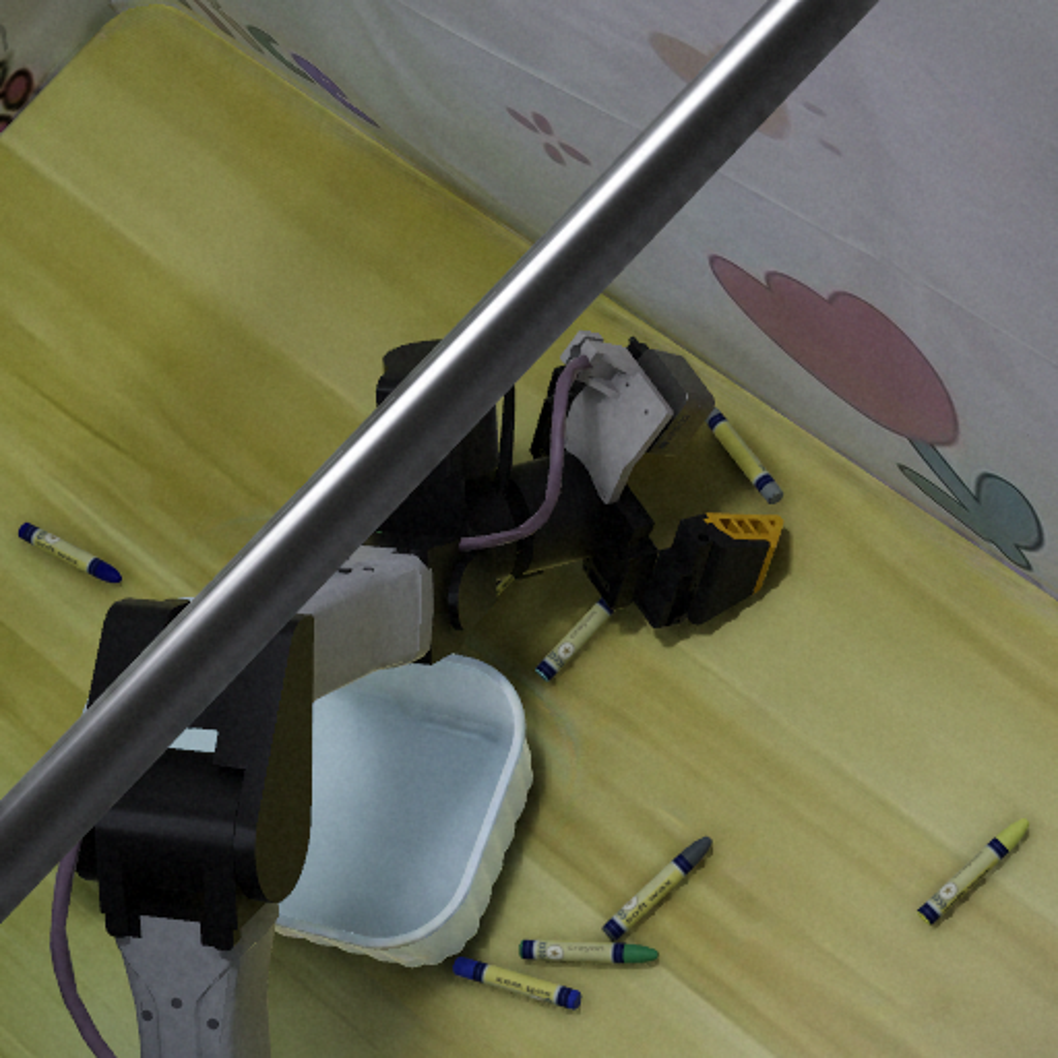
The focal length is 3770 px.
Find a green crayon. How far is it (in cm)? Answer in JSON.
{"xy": [561, 947], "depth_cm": 192.0}
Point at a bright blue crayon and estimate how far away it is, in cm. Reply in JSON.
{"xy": [496, 976], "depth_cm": 192.3}
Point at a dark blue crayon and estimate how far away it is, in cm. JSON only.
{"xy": [25, 530], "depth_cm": 212.4}
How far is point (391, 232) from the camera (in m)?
2.163
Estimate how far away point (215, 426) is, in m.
2.135
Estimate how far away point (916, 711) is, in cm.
193.9
